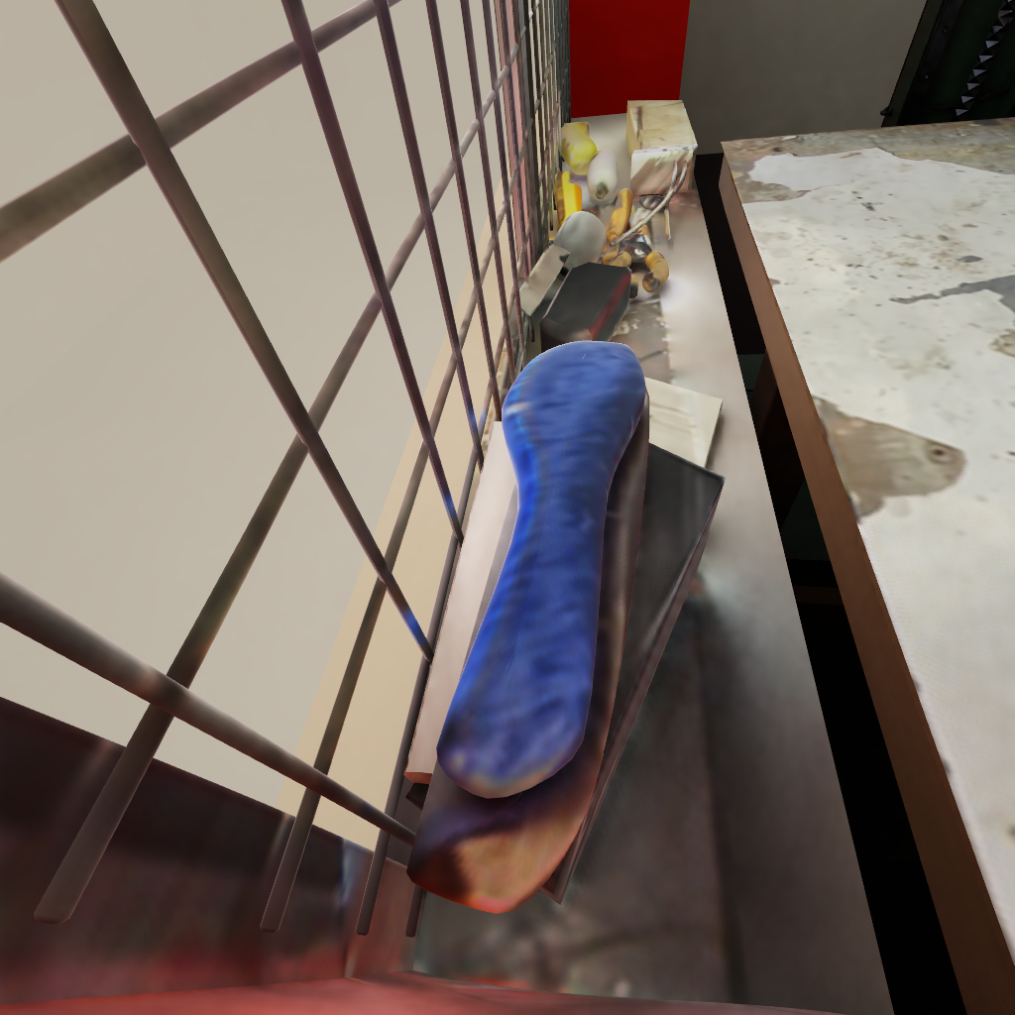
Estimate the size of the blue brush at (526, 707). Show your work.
True size ~ 18.9 cm
Opposite edges: (484, 910), (602, 341)
Size in pixels = sqrt((602 - 484)**2 + (910 - 341)**2) = 581 px
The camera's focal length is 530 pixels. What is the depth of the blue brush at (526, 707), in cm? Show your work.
Depth = focal length * true size / size in pixels = 530 * 18.9 / 581 = 17.2 cm
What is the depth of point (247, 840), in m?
0.10
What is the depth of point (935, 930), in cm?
68.8
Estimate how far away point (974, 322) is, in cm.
27.9
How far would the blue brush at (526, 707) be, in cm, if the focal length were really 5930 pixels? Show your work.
Depth = focal length * true size / size in pixels = 5930 * 18.9 / 581 = 192.9 cm
